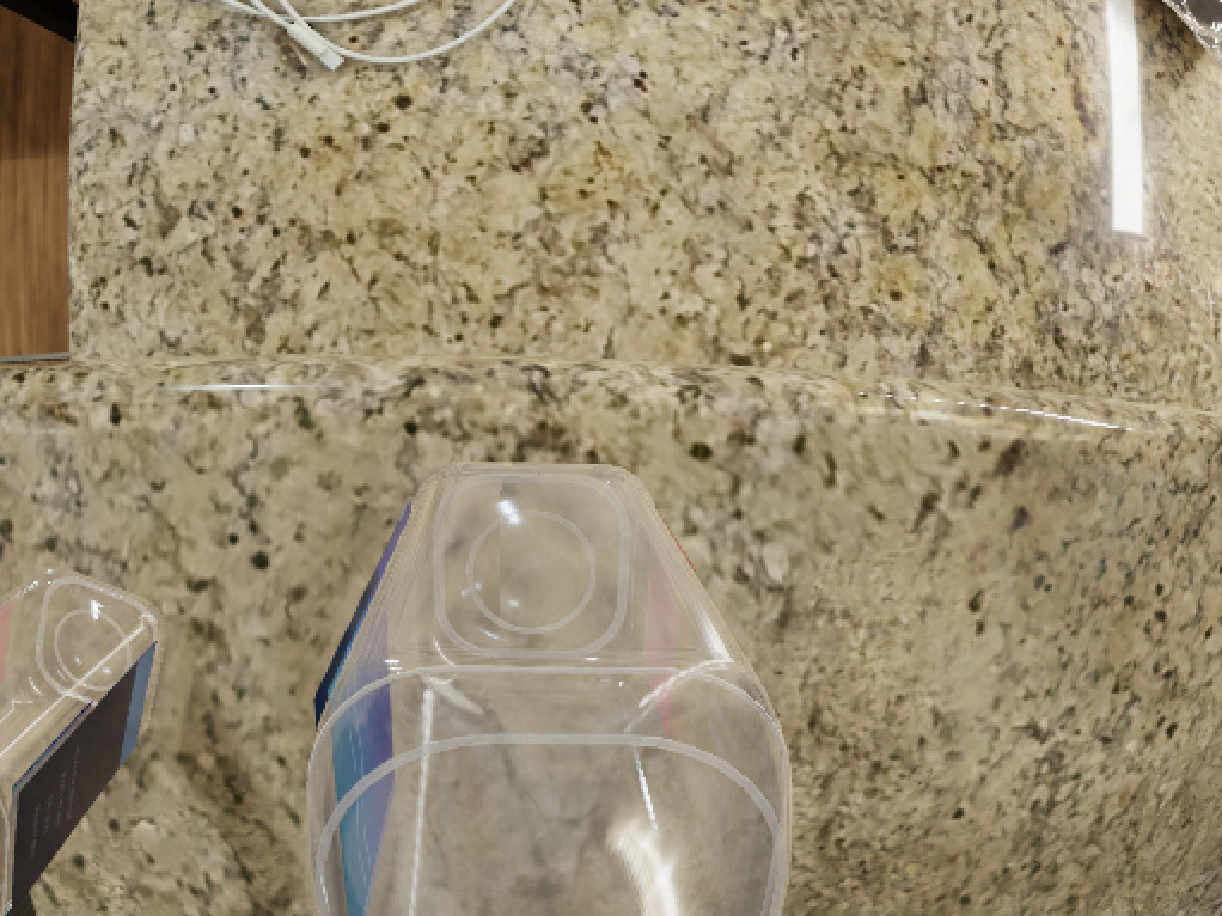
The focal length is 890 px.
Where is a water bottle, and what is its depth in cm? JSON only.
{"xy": [599, 675], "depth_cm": 9.6}
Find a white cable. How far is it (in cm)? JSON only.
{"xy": [309, 41], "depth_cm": 34.8}
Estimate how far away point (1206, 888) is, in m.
0.358
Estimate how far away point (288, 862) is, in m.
0.332
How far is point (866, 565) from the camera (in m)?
0.305
